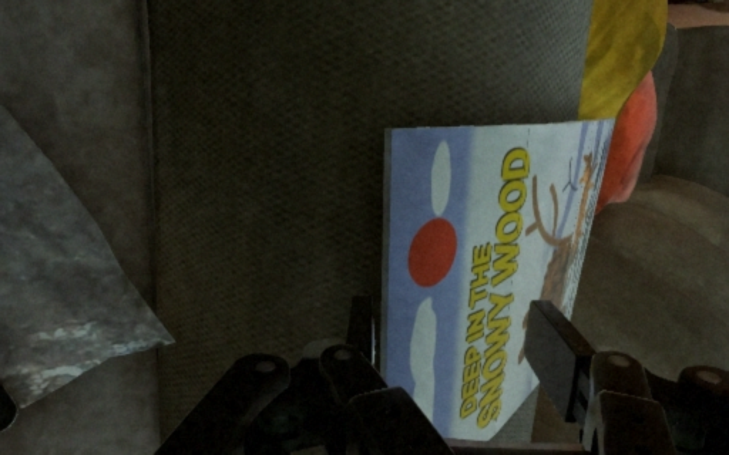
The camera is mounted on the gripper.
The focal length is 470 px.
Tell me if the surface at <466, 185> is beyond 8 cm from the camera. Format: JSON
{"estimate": true}

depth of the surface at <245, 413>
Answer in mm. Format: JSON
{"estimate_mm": 95}

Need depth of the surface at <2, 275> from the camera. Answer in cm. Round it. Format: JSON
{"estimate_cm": 18}

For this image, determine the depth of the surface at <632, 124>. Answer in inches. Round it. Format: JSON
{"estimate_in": 39}

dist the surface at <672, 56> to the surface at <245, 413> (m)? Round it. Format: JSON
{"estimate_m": 2.03}

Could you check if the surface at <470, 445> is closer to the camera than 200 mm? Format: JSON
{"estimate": true}

